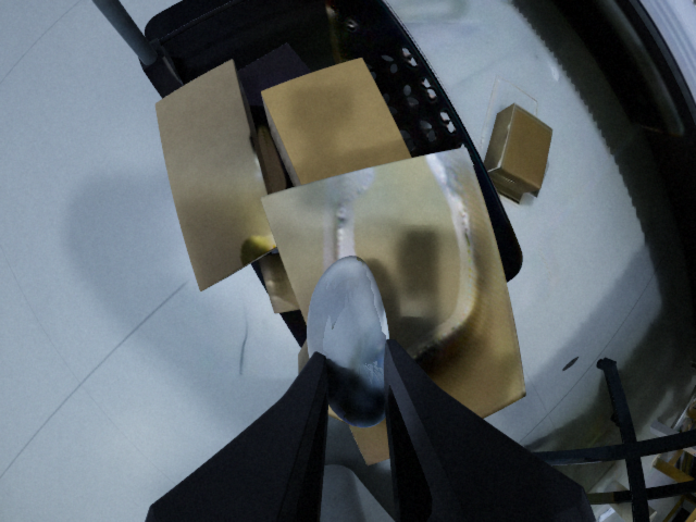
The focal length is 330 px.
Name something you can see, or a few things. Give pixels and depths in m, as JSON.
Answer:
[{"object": "carton", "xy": [206, 198], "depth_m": 0.230}, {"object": "small cardboard box", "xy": [514, 162], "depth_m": 0.540}]

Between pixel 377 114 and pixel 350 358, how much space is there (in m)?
0.205

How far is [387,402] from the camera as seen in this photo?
0.092 meters

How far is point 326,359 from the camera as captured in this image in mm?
94

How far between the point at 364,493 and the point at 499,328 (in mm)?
546

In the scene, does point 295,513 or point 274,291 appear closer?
point 295,513

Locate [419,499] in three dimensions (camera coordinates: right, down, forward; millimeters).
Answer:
(19, 64, 70)

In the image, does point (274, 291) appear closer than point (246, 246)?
No

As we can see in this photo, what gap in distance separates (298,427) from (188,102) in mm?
259

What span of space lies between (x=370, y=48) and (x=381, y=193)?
1.399ft

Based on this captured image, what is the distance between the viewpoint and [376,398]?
98 mm

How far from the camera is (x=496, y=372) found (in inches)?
6.50

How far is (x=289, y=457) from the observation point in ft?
0.157

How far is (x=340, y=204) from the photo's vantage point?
14.6 centimetres

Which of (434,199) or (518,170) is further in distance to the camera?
(518,170)

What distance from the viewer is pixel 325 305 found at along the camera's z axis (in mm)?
98

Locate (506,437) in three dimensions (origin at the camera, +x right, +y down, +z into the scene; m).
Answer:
(0.027, 0.030, 0.046)

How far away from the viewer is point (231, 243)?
23.6 centimetres
